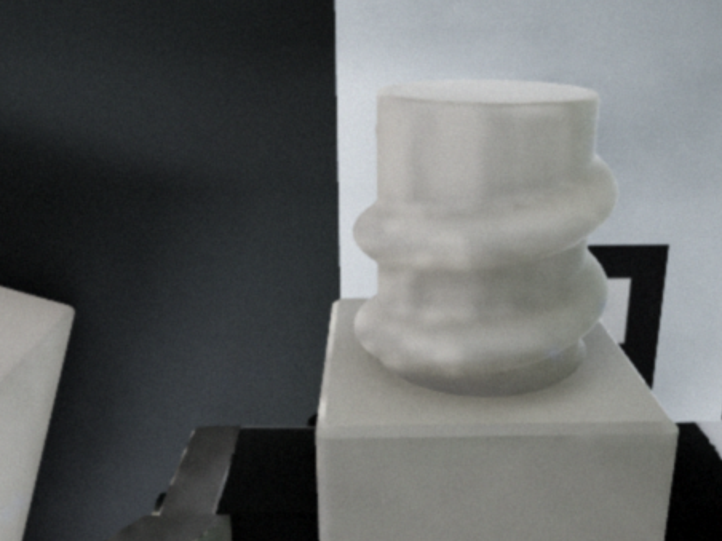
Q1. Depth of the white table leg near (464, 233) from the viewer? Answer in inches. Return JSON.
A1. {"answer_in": 2.4}

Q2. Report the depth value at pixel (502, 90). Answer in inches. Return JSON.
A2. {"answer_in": 2.6}

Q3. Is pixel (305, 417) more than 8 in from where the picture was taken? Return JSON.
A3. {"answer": false}

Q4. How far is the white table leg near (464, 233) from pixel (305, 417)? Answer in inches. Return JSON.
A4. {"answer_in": 3.2}

